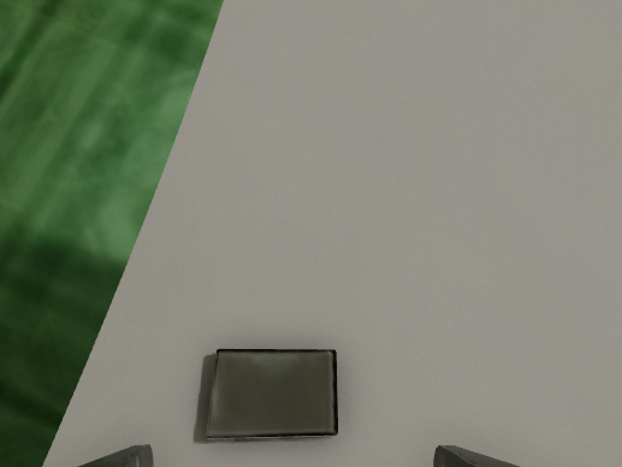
Tell me the horizontal and vertical moves to align the end effector with the spot at pixel (23, 247). Answer in mm. Answer in JSON. Count right and up as positive. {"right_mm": -144, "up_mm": 8}
how far is the small grey rectangular block at (280, 401) off the gripper centerline, left or right, in mm? Answer in JSON. Use signs: + is right. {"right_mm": -1}
Move the end effector until it points at the spot at pixel (55, 30) — how far in each direction, sideways and vertical, in mm? Answer in JSON. Positive means right and up. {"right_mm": -136, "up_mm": 141}
State the lateral offset of the spot at pixel (138, 407) with respect to the gripper tips. Answer in mm. Answer in JSON. Use signs: + is right. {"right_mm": -27}
What is the depth gap between the gripper fingertips and the small grey rectangular block at (280, 401), along the approach direction only, in mm? Answer in JSON. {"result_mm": 32}
Estimate how much forward motion is left before the fingertips come level with the spot at pixel (55, 30). Answer in mm. Answer in JSON. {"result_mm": 381}
Tell me the along-axis distance from the gripper's tips to the spot at pixel (23, 247). Answer in mm. Answer in JSON. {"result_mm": 327}
